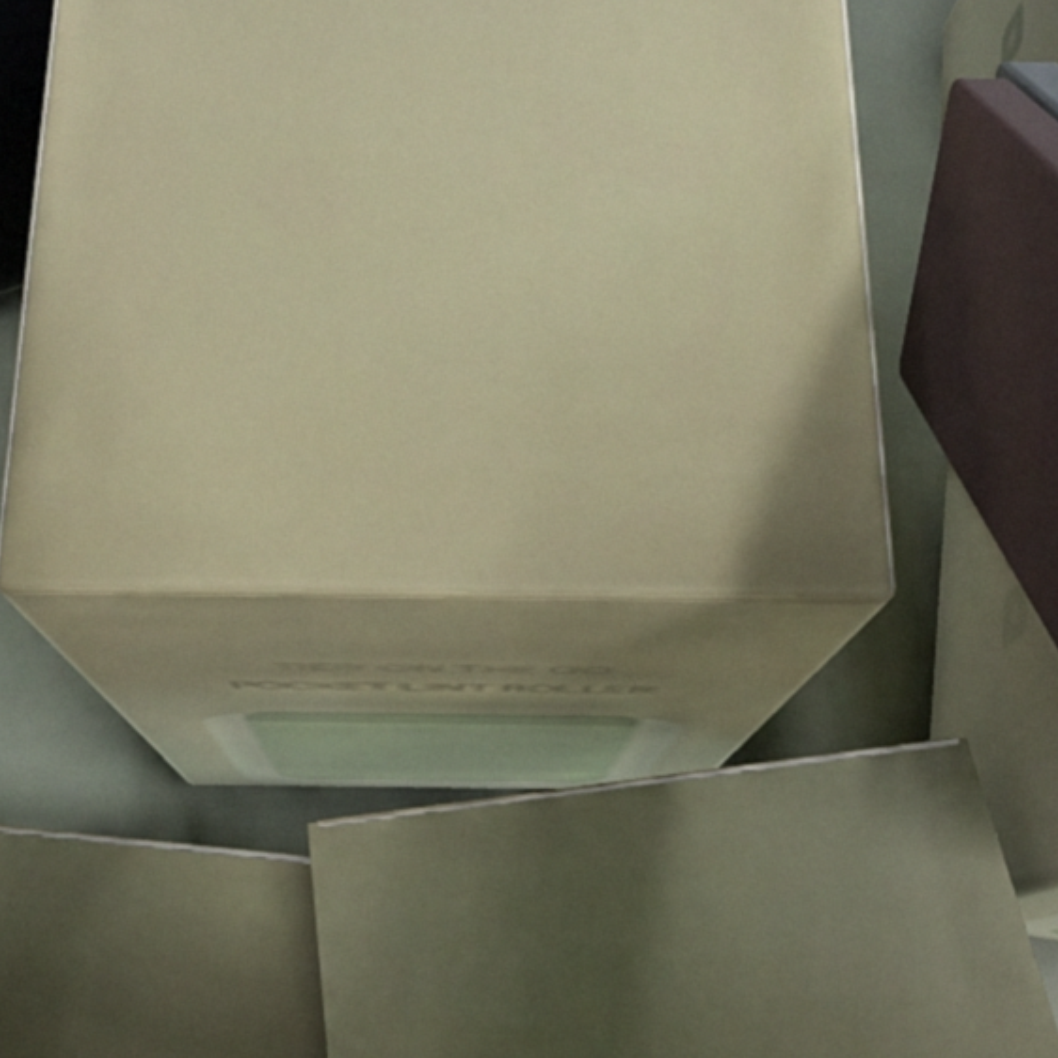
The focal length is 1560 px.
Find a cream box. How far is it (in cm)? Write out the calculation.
Location: (290, 369)
Endpoints: (21, 319), (873, 325)
Size in pixels = sqrt((873 - 21)**2 + (325 - 319)**2) = 852 px
Real size ~ 4.8 cm
Depth = focal length * real size / size in pixels = 1560 * 4.8 / 852 = 8.8 cm
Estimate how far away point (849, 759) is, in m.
0.114
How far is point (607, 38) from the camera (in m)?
0.094
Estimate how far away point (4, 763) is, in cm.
15.0
